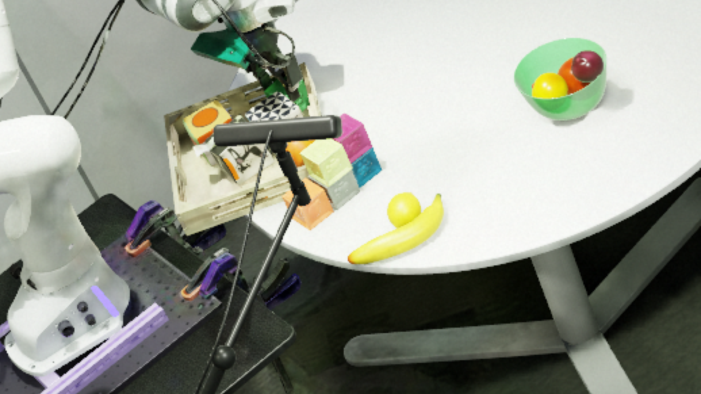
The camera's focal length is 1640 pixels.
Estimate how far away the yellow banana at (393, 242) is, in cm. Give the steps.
True span ≈ 15.6 cm
Opposite edges: (363, 264), (443, 208)
Span in the image = √((443 − 363)² + (264 − 208)²) = 98 px
Distance from the camera = focal length × true span ÷ span in the image = 1640 × 15.6 ÷ 98 = 261.1 cm
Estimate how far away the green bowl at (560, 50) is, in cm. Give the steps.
True span ≈ 15.1 cm
Opposite edges: (514, 79), (605, 79)
Span in the image = 605 − 514 = 91 px
Distance from the camera = focal length × true span ÷ span in the image = 1640 × 15.1 ÷ 91 = 272.1 cm
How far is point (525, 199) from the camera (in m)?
2.586
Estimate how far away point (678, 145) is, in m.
2.545
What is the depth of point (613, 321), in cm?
330.4
